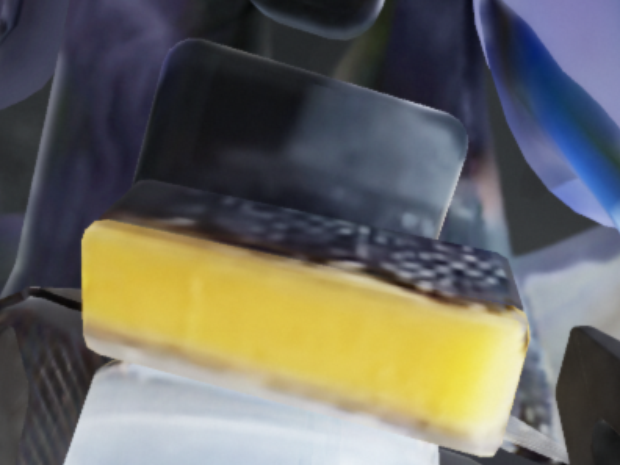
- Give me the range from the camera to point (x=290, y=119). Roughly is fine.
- 14 cm
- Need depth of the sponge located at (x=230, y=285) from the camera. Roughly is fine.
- 12 cm
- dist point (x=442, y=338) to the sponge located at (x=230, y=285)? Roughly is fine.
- 3 cm
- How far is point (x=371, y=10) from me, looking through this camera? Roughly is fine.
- 16 cm
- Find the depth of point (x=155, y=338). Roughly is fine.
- 12 cm
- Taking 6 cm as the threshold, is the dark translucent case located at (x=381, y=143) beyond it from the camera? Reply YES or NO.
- YES
